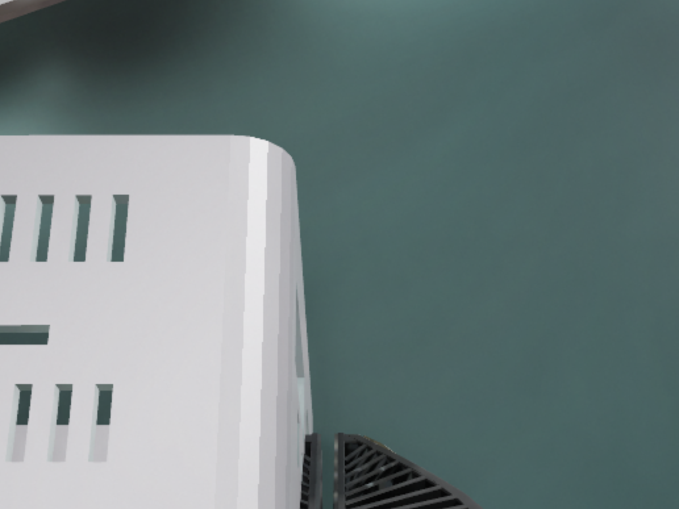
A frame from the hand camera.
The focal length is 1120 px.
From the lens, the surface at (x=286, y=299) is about 15 cm away.
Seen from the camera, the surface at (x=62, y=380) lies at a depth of 14 cm.
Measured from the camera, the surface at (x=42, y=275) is 14 cm away.
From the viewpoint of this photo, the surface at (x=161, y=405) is 14 cm away.
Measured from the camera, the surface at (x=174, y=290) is 14 cm away.
